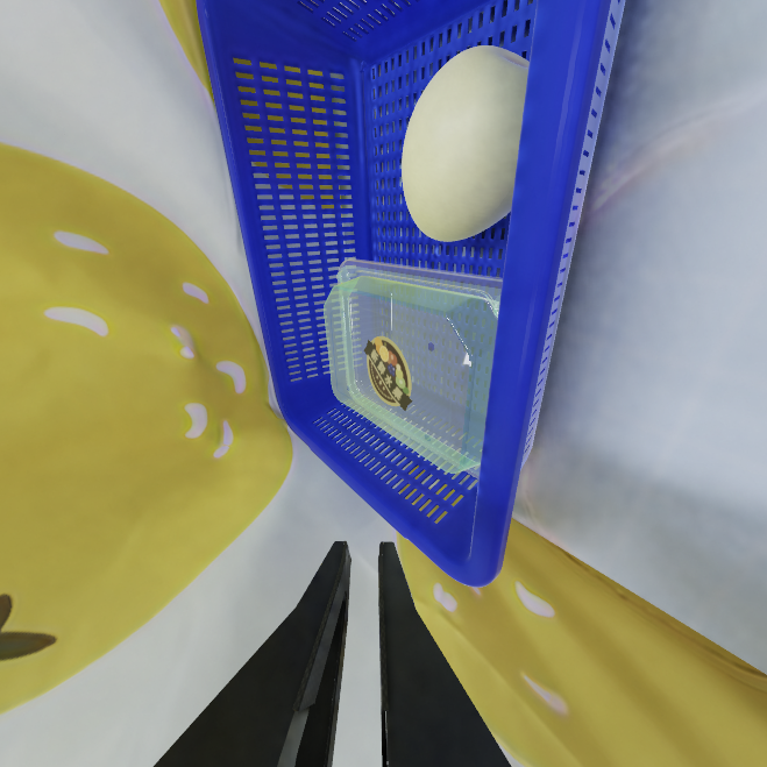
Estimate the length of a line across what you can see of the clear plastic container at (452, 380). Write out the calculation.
Physical span ~ 12.2 cm
Edge pixels: (395, 438), (416, 266)
Span in the image = sqrt((416 - 395)**2 + (438 - 266)**2) = 173 px
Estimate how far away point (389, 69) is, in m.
0.239
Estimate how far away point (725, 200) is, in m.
0.144
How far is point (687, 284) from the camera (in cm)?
16.1
